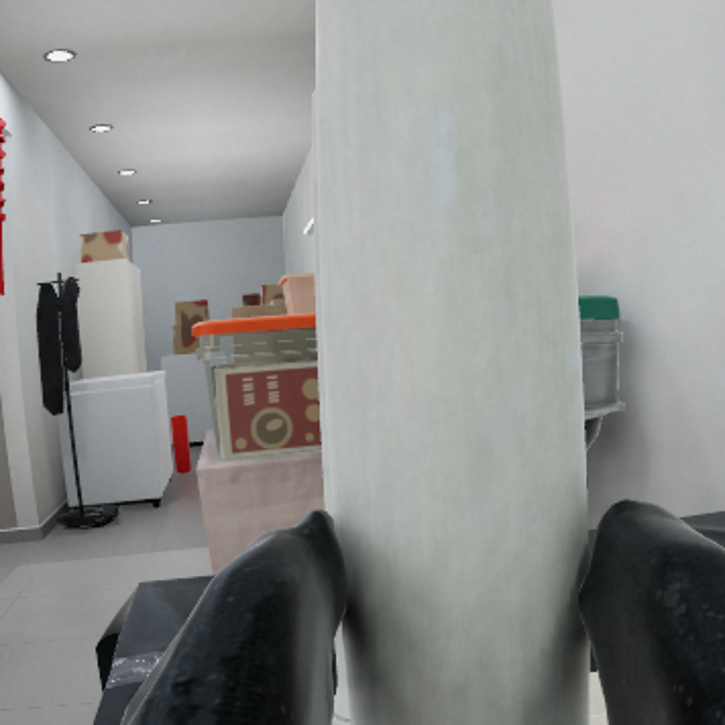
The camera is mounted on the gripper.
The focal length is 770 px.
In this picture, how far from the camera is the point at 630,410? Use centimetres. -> about 149.1 centimetres
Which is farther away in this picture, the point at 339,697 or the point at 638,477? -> the point at 638,477
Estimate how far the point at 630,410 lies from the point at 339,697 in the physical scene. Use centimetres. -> about 117.3 centimetres
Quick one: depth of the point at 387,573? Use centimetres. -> about 8.8 centimetres
